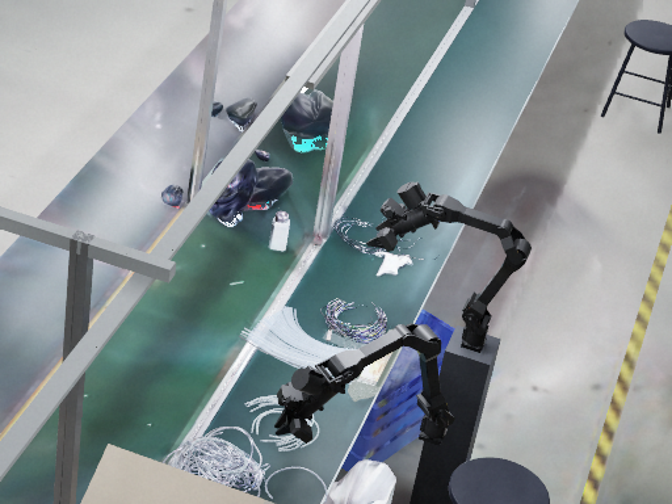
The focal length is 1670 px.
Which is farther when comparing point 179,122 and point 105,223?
point 179,122

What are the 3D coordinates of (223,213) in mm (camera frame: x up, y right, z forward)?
(124, -360, 5354)

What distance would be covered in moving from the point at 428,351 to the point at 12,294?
1.316 metres

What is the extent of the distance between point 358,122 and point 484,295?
1.320 meters

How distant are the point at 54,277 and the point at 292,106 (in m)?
1.234

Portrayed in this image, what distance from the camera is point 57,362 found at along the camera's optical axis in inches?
183.40

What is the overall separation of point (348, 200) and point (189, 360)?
3.322 feet

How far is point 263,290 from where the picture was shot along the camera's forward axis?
16.646 ft

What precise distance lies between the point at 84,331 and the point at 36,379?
4.565 feet

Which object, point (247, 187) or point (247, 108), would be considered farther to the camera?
point (247, 108)

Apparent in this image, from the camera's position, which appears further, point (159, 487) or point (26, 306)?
point (26, 306)

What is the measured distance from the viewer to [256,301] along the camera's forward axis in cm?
502.5

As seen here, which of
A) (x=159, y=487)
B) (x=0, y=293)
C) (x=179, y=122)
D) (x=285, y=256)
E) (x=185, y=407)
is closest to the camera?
(x=159, y=487)

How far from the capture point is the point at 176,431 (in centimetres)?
449.8

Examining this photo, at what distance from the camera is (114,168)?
5.509m

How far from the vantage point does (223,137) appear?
5769 millimetres

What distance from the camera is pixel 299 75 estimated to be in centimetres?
382.7

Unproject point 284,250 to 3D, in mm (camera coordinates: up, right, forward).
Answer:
(6, -163, 5255)

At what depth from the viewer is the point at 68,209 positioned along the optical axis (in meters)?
5.279

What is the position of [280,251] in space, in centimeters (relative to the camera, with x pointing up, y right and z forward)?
(0.2, -17.6, 525.7)

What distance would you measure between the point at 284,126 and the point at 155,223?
0.790 meters

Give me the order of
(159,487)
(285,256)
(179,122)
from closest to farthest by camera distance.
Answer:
(159,487)
(285,256)
(179,122)

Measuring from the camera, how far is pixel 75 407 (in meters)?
3.347
